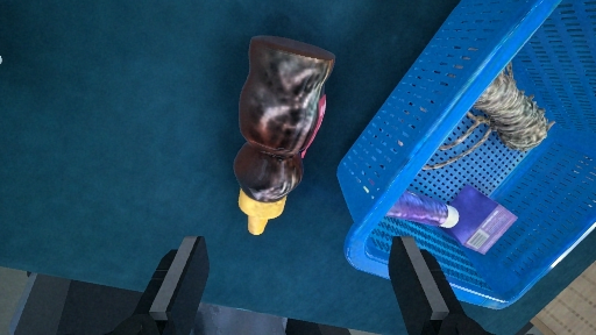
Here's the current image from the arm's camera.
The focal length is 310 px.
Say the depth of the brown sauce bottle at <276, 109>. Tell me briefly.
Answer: Estimated at 20.0 cm.
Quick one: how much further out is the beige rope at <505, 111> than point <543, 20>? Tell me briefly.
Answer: About 13.3 cm further away.
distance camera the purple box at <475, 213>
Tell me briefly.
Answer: Somewhere near 39.1 cm.
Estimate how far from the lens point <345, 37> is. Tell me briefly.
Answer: Approximately 25.5 cm.
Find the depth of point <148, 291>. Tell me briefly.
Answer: Looks like 10.7 cm.
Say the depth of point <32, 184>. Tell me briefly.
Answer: Depth: 22.2 cm.
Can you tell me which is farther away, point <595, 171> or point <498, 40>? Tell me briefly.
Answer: Point <595, 171>.
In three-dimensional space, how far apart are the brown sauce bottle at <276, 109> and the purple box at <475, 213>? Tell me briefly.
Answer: About 31.8 cm.
